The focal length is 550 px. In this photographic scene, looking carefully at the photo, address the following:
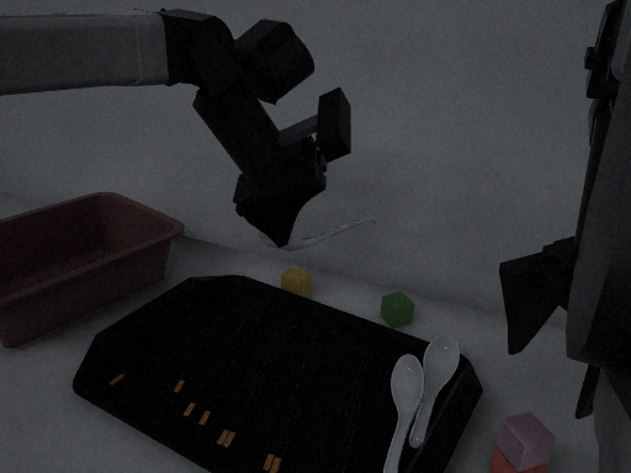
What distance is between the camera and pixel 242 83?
52.3 cm

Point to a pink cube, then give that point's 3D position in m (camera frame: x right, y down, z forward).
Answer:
[518,444], at (0.183, 0.187, 0.496)

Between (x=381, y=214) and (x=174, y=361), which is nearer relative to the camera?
(x=174, y=361)

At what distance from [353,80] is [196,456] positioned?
0.500 meters

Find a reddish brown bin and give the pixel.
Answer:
(117,258)

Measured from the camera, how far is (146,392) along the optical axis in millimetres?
618

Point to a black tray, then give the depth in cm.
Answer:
(377, 414), 59.9 cm

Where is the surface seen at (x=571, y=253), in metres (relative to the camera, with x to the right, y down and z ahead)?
(0.190, 0.012, 0.409)

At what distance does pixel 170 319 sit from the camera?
73.1 centimetres

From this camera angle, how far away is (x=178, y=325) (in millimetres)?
732

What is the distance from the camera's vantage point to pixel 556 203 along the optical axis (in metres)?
0.698

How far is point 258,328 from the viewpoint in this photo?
733 mm

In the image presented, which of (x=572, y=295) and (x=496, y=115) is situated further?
(x=496, y=115)

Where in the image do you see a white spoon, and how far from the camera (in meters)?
(300, 243), 0.670 meters

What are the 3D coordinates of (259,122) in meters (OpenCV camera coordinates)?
(-0.055, -0.112, 0.539)

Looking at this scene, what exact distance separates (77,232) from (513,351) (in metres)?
0.705

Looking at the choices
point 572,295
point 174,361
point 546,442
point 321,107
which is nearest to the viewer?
point 572,295

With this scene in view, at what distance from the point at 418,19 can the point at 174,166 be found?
46.5 centimetres

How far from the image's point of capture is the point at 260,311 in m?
0.770

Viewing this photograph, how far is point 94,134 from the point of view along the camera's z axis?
38.14 inches

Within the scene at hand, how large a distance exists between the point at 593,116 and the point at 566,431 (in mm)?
358
